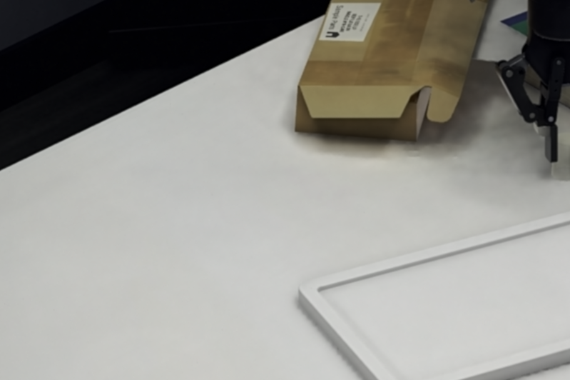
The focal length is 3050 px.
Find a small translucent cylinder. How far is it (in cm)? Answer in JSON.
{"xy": [568, 170], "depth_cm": 289.6}
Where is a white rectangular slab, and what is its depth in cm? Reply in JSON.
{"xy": [562, 293], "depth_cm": 272.8}
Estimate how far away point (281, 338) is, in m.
2.677
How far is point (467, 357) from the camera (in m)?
2.644
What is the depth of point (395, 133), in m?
2.948
